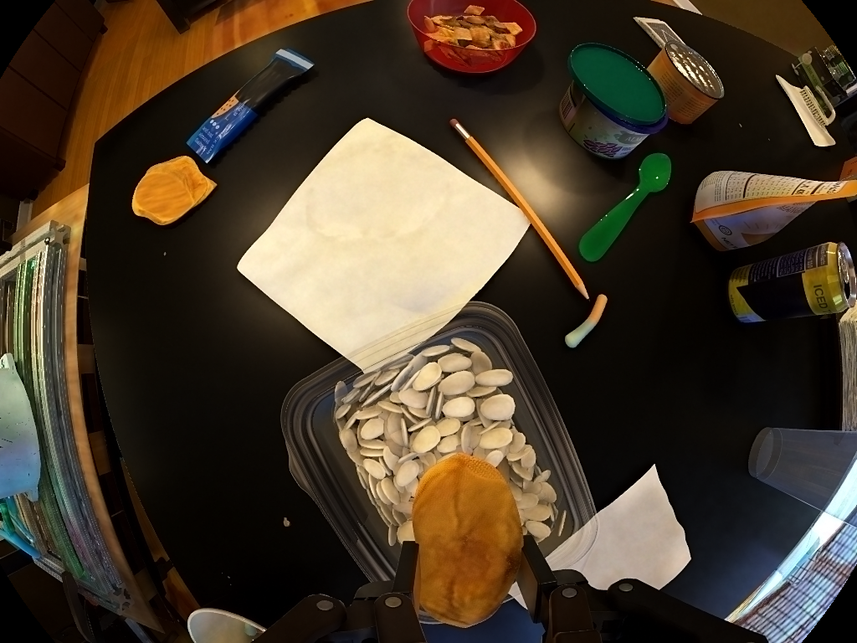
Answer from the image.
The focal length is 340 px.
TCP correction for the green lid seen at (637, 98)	right: 15 centimeters, then up: 28 centimeters
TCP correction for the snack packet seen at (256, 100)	left: 17 centimeters, then up: 31 centimeters
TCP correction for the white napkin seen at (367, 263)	left: 6 centimeters, then up: 15 centimeters
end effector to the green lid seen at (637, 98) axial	5 centimeters
